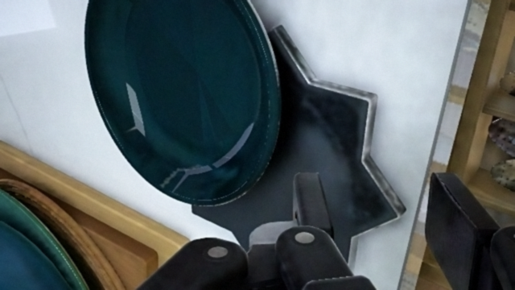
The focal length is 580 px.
> Report the depth value at the dark teal small dish located at [146, 68]. Reply in plain English.
Estimated at 31.5 cm.
> If the end effector should aim straight at the dark teal small dish located at [146, 68], what in-plane move is needed? Reply in plain English.
Shift it 9.3 cm left and 0.6 cm up.
> Measure how far the spot at [372, 36] sits above or below the gripper's centerline in the wrist view. Reply in plain English.
Moving 3.3 cm up aligns it.
> The spot at [1, 94]: nearer than 74 cm to the end effector's fingertips?
Yes
> Determine how far the end effector tips are from the spot at [78, 43]. Reply in plain English.
25.5 cm from the fingertips.
> Is the spot at [372, 36] beyond where the jaws end up after a 4 cm advance along their pointing direction?
Yes
> Is the spot at [372, 36] right of the gripper or left of it? Reply in plain English.
The answer is right.
